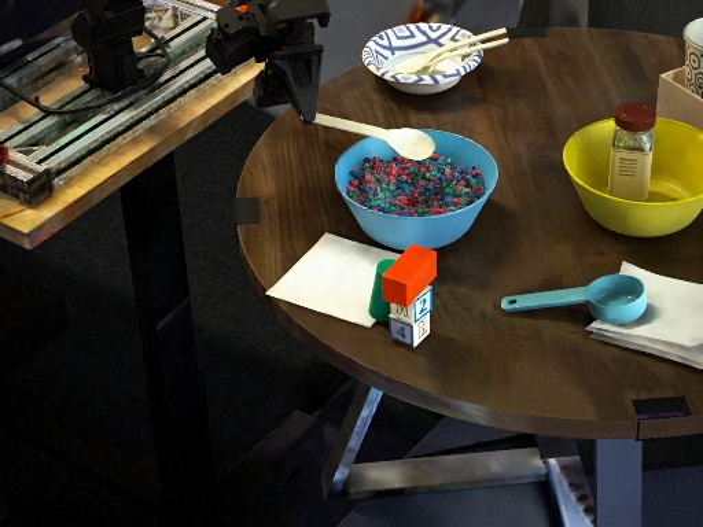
Input: What's the distance between the letter cube seen at (409,336) and the white paper seen at (330,283)? I need it in meters.
Output: 0.13 m
Input: Is the spoon seen at (418,151) farther from the camera than point (217,383)?
Output: No
Input: Give the depth of point (593,323) relative to the camera. I need it in meters.
Output: 1.49 m
Input: Camera-to-teal measuring scoop seen at (617,299) range? I need it in meters.
Output: 1.53 m
Input: Is distance camera to the blue bowl seen at (396,225) smaller than 0.71 m?
Output: No
